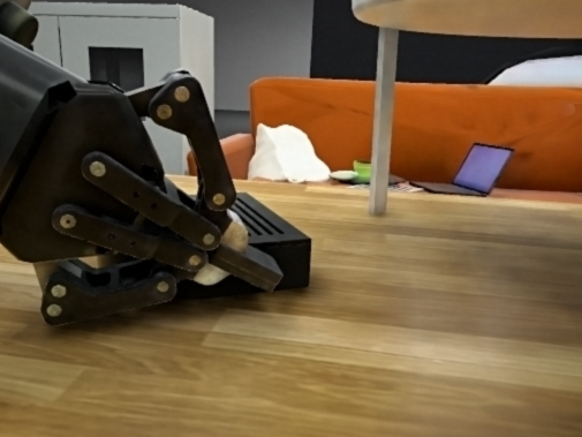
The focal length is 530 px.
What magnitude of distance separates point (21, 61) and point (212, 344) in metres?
0.13

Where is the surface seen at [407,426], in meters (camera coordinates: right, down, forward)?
(0.040, 0.072, 0.180)

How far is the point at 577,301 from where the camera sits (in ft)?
0.97

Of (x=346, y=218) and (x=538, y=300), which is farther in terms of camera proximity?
(x=346, y=218)

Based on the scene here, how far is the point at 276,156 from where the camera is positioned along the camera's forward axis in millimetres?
2199

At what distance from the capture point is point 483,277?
12.80 inches

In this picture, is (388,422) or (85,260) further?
(85,260)

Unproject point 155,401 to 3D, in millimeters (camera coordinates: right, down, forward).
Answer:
(-49, 66, 187)

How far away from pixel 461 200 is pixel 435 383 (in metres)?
0.36

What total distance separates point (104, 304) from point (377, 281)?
15.5cm

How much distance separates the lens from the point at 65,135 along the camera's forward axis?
0.670ft

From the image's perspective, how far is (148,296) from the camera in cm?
23.8

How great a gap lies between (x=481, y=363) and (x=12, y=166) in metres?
0.20

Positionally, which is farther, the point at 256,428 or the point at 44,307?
the point at 44,307

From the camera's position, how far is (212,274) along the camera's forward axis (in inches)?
9.86

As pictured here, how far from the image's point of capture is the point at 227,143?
6.944ft

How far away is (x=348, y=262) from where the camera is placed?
1.120 feet

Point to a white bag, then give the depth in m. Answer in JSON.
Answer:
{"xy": [292, 157], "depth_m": 2.206}
